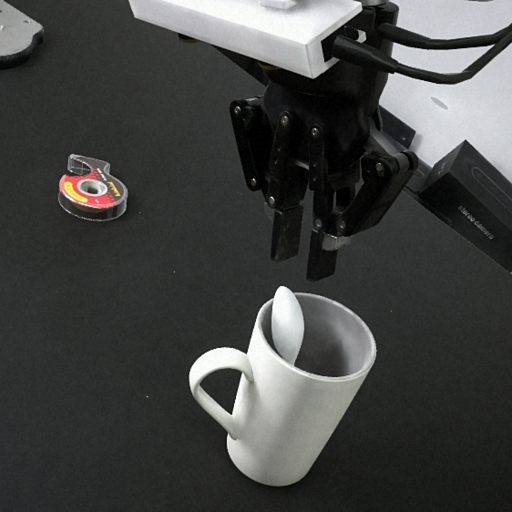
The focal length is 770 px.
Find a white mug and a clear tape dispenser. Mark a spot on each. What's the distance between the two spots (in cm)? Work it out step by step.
White mug: pixel (262, 418), depth ≈ 53.2 cm
Clear tape dispenser: pixel (91, 189), depth ≈ 79.2 cm
Gap in the image plane ≈ 25.7 cm
Depth gap = 79.2 - 53.2 = 26.0 cm
Total distance = √(gap in the image plane² + depth gap²) = √(25.7² + 26.0²) = 36.6 cm
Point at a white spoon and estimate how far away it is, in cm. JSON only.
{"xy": [290, 331], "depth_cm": 54.1}
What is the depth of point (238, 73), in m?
1.120
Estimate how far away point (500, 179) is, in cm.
126.6
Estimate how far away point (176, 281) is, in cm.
72.7
